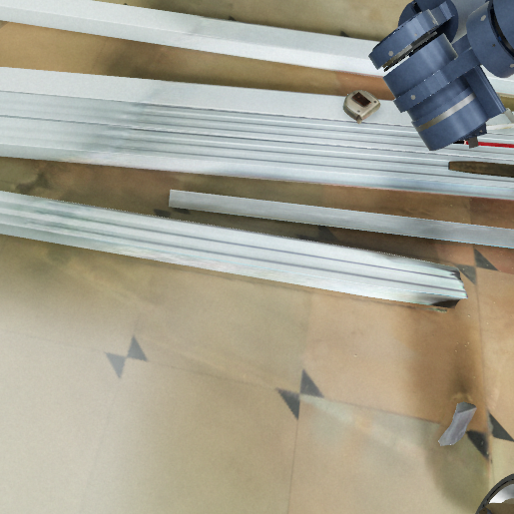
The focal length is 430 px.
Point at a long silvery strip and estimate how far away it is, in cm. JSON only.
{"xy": [265, 209], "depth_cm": 88.3}
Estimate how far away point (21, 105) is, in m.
0.981
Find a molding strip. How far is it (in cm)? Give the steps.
Location: (203, 251)
Opposite edges: (192, 266), (199, 223)
Apparent size = √((199 − 192)² + (266 − 223)²) = 44 px
Real size ≈ 8.3 cm
Depth = focal length × real size / apparent size = 430 × 8.3 / 44 = 81.1 cm
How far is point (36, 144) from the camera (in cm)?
92.8
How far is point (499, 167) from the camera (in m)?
0.891
